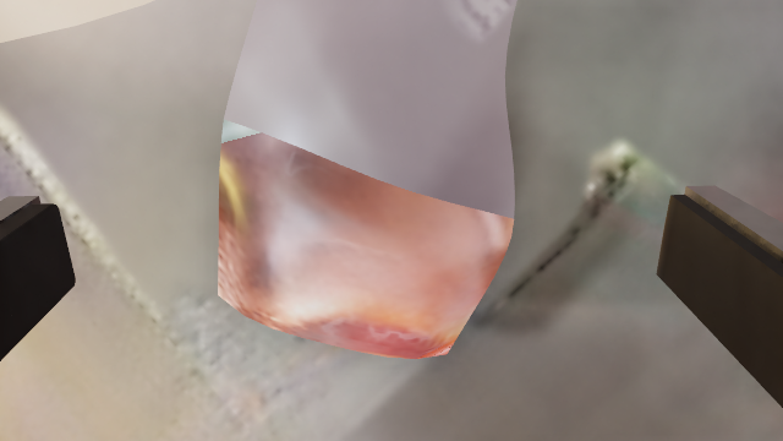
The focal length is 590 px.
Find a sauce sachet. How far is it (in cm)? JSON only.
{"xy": [392, 246], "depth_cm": 13.8}
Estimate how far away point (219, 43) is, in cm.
17.4
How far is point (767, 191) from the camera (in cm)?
17.5
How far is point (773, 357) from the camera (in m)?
0.059
